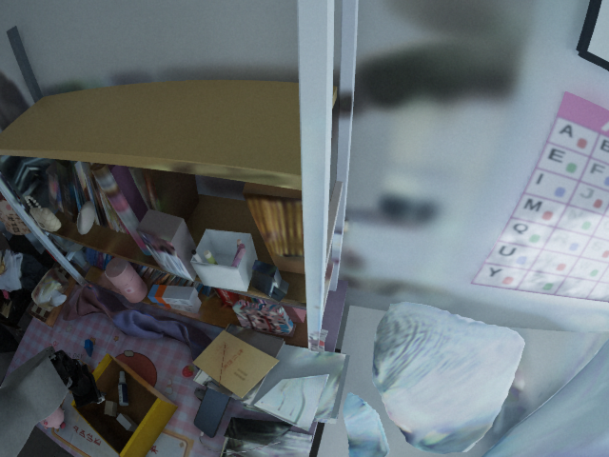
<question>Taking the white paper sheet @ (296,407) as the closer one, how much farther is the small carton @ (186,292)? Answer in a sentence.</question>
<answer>Seen from the camera, the small carton @ (186,292) lies further off than the white paper sheet @ (296,407) by about 16.2 centimetres.</answer>
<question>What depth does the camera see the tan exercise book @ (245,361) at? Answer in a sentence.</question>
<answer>The range from the camera to the tan exercise book @ (245,361) is 77.8 centimetres.</answer>
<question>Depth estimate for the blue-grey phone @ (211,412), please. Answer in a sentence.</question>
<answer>Along the camera's viewing axis, the blue-grey phone @ (211,412) is 71.8 centimetres out.</answer>
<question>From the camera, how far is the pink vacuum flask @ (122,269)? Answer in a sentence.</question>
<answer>The pink vacuum flask @ (122,269) appears at a camera distance of 83.7 centimetres.</answer>
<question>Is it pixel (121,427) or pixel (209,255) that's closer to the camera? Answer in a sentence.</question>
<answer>Weighing pixel (121,427) against pixel (209,255) for camera distance, the nearer is pixel (209,255).</answer>
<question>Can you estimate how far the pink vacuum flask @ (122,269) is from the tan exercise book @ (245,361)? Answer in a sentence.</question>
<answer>In the real scene, the tan exercise book @ (245,361) and the pink vacuum flask @ (122,269) are separated by 46.9 centimetres, point to point.</answer>
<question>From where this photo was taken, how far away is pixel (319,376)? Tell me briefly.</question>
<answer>From the lens, pixel (319,376) is about 76.8 centimetres away.</answer>
